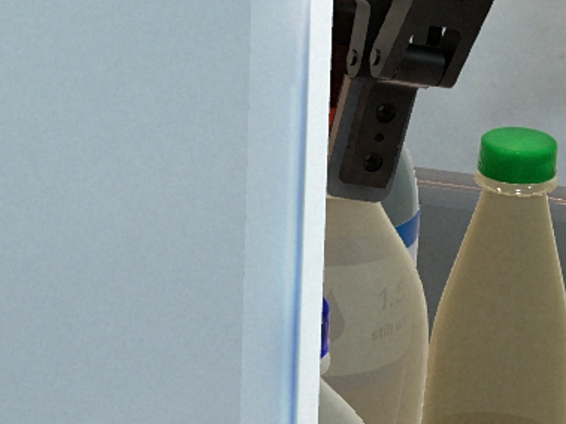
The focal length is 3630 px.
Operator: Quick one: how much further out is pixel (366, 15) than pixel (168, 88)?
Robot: Something like 0.204 m.
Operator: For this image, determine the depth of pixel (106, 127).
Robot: Pixel (106, 127) sits about 0.890 m away.
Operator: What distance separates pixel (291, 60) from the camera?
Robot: Roughly 0.873 m.
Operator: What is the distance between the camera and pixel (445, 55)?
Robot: That's 1.075 m.
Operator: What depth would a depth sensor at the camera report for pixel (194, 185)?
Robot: Pixel (194, 185) sits about 0.890 m away.
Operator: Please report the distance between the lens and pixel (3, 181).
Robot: Estimated at 0.901 m.
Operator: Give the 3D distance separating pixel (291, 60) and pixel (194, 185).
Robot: Roughly 0.042 m.
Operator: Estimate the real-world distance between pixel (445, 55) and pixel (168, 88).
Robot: 0.208 m
